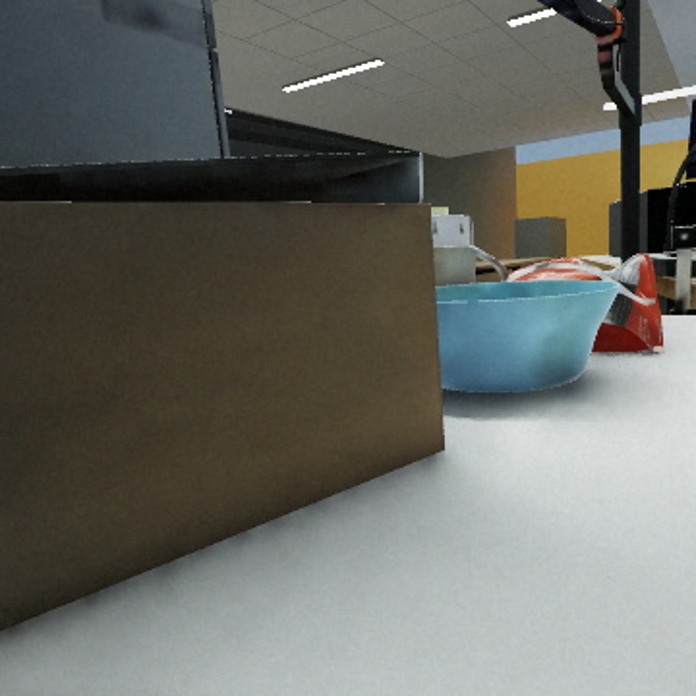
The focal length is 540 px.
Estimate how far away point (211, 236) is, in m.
0.19
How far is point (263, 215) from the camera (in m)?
0.20
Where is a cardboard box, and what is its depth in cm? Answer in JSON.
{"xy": [16, 308], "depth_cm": 15.2}
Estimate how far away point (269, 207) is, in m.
0.20
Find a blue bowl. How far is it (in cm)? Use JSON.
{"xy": [553, 319], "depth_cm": 34.5}
